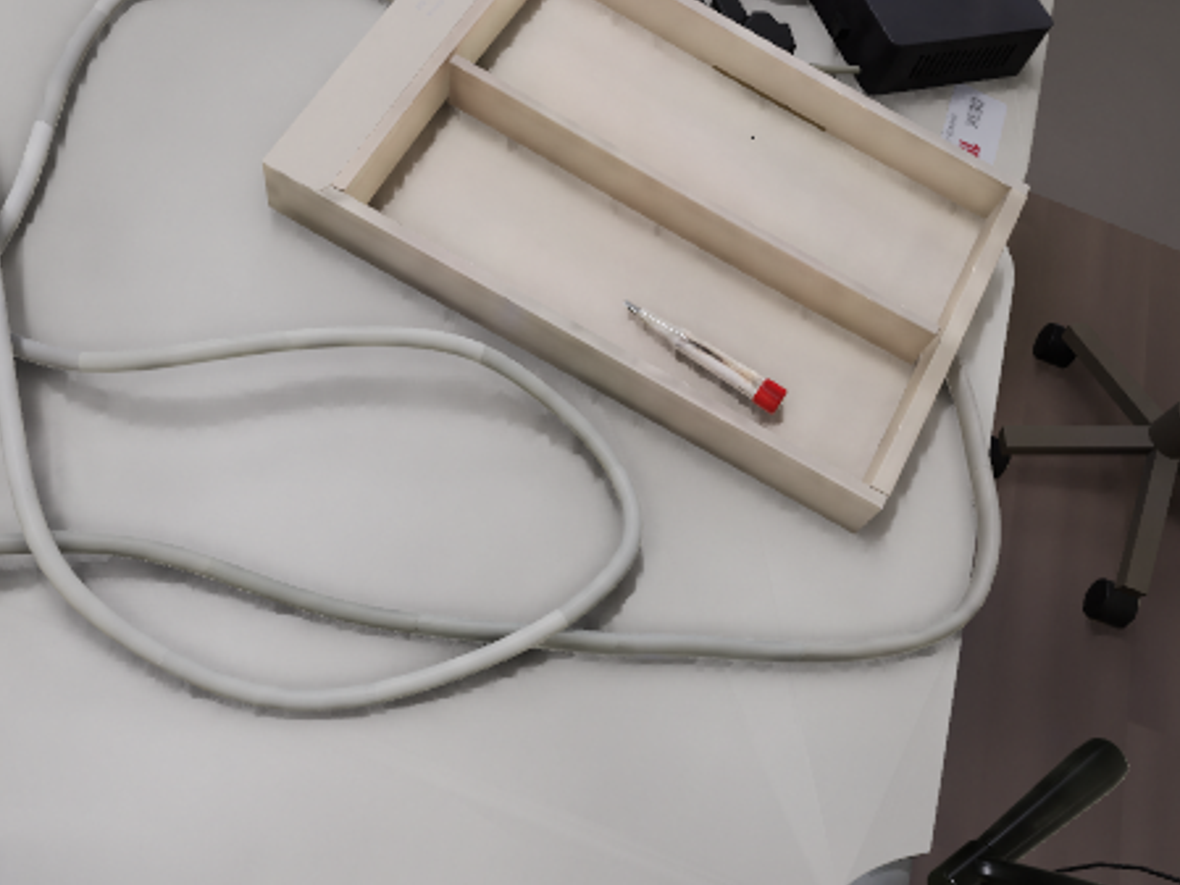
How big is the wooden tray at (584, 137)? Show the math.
Actual span ≈ 28.0 cm
Edge pixels: (365, 36), (950, 366)
Span in the image = √((950 − 365)² + (366 − 36)²) = 672 px
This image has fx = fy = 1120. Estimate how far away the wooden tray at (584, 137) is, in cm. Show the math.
Depth = focal length × actual span / span in the image = 1120 × 28.0 / 672 = 46.7 cm
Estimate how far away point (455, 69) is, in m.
0.476
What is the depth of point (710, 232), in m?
0.483
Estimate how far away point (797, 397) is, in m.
0.478
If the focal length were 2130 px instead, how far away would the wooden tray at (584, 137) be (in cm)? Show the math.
Depth = focal length × actual span / span in the image = 2130 × 28.0 / 672 = 88.8 cm
